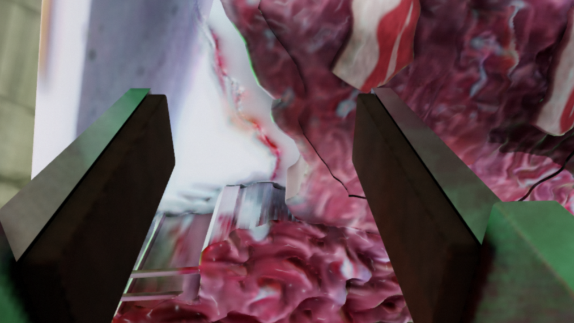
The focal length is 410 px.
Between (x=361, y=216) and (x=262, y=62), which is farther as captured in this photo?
(x=361, y=216)

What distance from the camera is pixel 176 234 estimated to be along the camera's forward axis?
202mm

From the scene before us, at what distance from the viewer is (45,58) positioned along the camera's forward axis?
0.375ft

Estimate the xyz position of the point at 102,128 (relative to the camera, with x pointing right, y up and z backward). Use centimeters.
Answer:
(-2.7, 0.5, -6.2)

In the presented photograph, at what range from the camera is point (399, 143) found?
0.059 meters

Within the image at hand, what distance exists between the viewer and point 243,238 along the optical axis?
0.173 m

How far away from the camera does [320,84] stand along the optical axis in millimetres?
143

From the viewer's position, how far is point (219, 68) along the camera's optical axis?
17.7 centimetres

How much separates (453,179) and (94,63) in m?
0.107

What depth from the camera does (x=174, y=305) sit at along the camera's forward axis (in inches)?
6.52

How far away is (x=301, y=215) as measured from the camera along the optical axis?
18.2 cm

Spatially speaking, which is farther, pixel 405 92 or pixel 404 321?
pixel 404 321

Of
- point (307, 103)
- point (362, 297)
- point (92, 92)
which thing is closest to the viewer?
point (92, 92)

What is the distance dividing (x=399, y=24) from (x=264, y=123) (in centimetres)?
8.2

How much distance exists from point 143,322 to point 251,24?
0.119 meters

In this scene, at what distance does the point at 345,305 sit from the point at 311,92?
107 mm

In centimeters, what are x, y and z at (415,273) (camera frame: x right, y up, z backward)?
(1.5, -1.3, -4.9)
